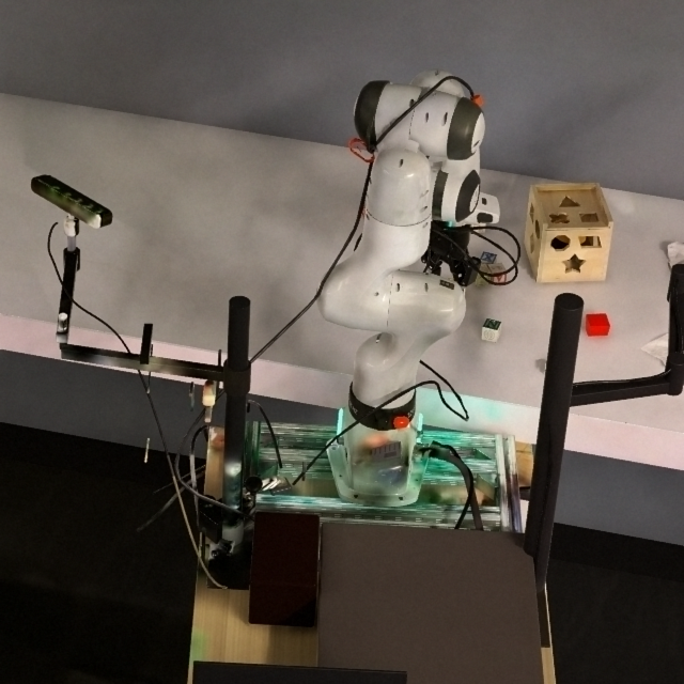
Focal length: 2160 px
Could you tell me how far apart the dark rectangular box at (x=294, y=595) and the wooden shape sorter cube at (x=585, y=218) really are?
(a) 0.62 m
(b) 1.19 m
Answer: b
Find out if the dark rectangular box at (x=294, y=595) is farther than 5 m from the camera
(a) Yes
(b) No
Answer: b
When you look at this photo, can you tell me which of the two, point (x=546, y=649) or point (x=600, y=496), is positioned farther away from the camera that took it?
(a) point (x=600, y=496)
(b) point (x=546, y=649)
Answer: a
How far away does point (x=279, y=119) sit from the point where this was shot?
(a) 4.64 m
(b) 2.42 m
(c) 8.89 m
(d) 1.26 m
Answer: a
How much distance separates the camera from the wooden shape sorter cube at (x=585, y=218)?
(a) 4.36 m
(b) 6.52 m
Answer: a
Tell which is farther away: point (x=511, y=578) or point (x=82, y=122).
(a) point (x=82, y=122)
(b) point (x=511, y=578)
Answer: a
